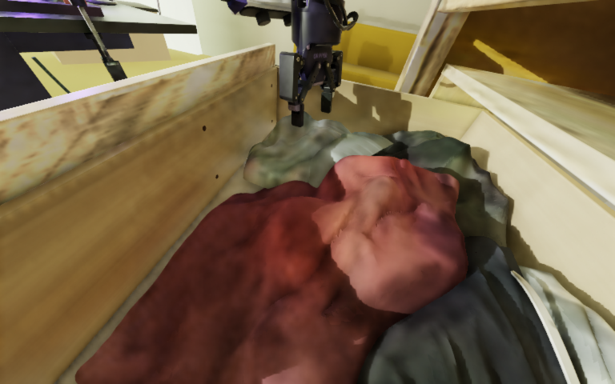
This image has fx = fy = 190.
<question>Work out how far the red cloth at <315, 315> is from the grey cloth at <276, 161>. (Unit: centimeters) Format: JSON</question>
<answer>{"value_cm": 24.1}</answer>
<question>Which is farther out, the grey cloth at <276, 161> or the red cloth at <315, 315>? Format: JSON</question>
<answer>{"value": "grey cloth"}</answer>
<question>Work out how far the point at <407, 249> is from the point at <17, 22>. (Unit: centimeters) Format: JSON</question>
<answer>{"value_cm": 56.3}</answer>
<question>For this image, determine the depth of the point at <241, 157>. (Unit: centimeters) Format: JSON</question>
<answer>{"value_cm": 37.1}</answer>
